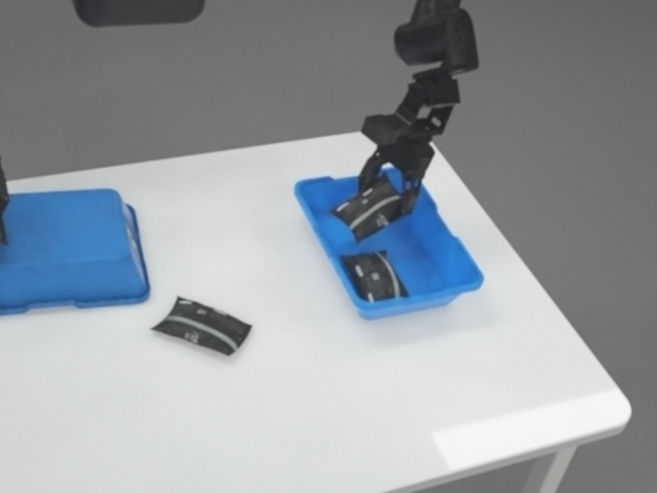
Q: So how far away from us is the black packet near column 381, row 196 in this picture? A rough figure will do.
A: Approximately 1.9 m.
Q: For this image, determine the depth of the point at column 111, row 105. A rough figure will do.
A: Approximately 3.4 m.
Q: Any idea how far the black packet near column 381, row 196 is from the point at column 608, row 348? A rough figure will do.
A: My estimate is 1.2 m.
